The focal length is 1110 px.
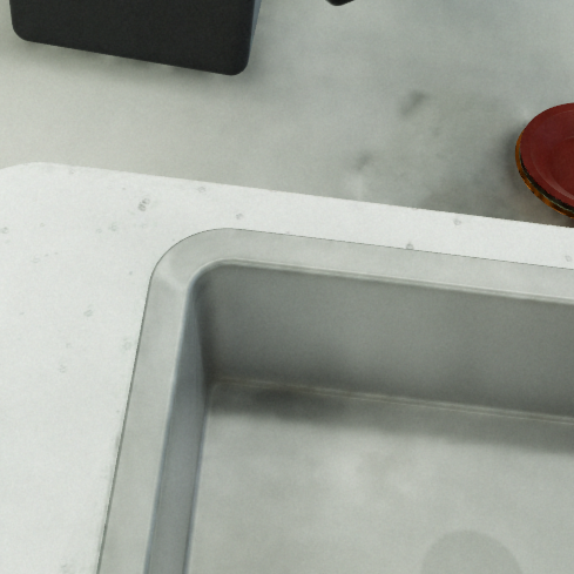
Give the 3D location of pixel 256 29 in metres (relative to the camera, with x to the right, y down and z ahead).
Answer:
(-0.036, -0.301, 1.291)

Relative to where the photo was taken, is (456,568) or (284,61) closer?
(456,568)

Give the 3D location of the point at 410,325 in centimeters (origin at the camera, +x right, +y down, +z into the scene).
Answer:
(4.5, 1.4, 39.9)

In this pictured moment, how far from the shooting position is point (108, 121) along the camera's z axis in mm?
1181

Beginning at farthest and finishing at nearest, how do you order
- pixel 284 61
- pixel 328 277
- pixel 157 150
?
1. pixel 284 61
2. pixel 157 150
3. pixel 328 277

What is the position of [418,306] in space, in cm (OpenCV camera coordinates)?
(4.7, 0.7, 39.1)

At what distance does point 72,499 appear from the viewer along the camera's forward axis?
32.5cm

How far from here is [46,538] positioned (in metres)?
0.32

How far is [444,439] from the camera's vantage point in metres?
0.42

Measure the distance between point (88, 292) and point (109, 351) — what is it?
0.079 ft

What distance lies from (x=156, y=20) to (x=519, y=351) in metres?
0.86

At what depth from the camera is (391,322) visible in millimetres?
398

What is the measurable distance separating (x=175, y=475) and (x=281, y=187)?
81.5 cm

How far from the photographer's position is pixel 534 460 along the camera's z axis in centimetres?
42.4

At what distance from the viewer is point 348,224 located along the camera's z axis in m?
0.40

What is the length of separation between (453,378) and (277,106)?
0.84 meters

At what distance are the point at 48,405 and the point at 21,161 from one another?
835 millimetres

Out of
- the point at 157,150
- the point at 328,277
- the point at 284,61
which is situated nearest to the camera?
the point at 328,277

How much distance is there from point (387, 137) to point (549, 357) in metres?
0.83

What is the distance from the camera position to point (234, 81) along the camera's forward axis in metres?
1.24

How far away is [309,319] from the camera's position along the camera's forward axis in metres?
0.40

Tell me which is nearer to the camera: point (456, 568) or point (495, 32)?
point (456, 568)
